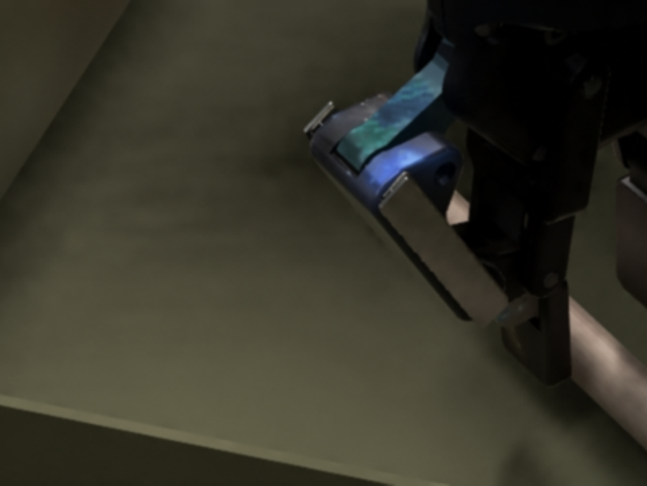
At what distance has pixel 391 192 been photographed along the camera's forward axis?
1.293ft

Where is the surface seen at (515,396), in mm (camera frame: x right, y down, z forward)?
(52, 41, 505)

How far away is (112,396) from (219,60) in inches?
5.92

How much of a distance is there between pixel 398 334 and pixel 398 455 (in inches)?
1.74

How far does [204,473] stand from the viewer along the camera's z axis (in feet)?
0.944

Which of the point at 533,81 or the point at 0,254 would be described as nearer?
the point at 533,81

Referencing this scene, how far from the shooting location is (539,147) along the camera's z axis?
1.383 feet

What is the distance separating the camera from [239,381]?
0.520m

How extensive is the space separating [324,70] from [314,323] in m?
0.115

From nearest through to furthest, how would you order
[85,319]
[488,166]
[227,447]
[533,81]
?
[227,447] < [533,81] < [488,166] < [85,319]

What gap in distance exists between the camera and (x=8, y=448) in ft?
0.990

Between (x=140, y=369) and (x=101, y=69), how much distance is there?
0.464ft

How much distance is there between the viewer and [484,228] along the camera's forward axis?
1.467 ft

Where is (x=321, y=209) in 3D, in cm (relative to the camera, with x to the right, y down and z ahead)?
(-0.1, -1.0, 56.7)

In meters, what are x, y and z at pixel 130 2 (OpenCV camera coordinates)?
(-0.068, -0.085, 0.657)

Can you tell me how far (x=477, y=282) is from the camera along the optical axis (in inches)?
16.83

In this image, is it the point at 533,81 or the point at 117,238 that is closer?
the point at 533,81

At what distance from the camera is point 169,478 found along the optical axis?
29.2 cm

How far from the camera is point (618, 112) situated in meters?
0.428

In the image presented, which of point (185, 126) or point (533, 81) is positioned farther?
point (185, 126)

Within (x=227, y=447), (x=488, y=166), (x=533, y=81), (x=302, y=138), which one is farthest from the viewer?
(x=302, y=138)

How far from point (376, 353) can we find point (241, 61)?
0.473 feet

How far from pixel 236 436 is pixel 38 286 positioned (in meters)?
0.090
